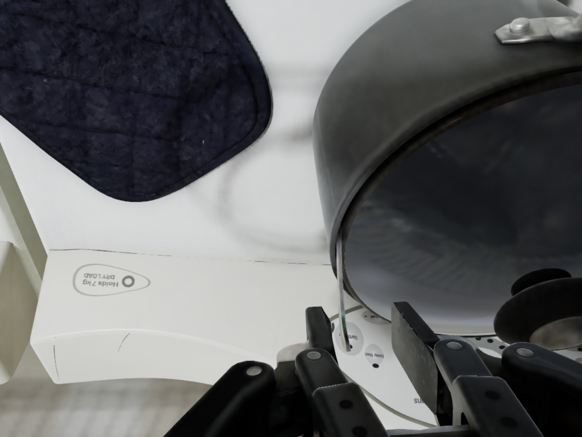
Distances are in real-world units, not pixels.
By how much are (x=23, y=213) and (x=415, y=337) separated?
1.254 ft

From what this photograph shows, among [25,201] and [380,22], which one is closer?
[380,22]

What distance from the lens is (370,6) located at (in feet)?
0.764

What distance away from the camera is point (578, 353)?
0.438 meters

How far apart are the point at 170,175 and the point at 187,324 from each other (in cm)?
14.6

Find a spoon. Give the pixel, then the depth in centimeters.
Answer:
[345,339], 16.8 centimeters

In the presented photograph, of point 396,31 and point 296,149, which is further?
point 296,149

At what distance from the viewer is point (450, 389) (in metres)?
0.104

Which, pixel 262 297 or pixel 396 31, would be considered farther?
pixel 262 297

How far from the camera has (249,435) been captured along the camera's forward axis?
0.112 meters

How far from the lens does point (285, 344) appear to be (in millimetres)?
376

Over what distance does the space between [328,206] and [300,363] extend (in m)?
0.107

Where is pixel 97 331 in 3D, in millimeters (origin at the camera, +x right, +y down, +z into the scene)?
(-173, 101, 350)

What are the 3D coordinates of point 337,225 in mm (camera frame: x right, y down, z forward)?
(23, 4, 195)

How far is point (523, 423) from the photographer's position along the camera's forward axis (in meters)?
0.081

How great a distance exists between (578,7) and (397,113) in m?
0.170

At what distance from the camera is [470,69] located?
159 millimetres

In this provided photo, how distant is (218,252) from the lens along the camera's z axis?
391 millimetres
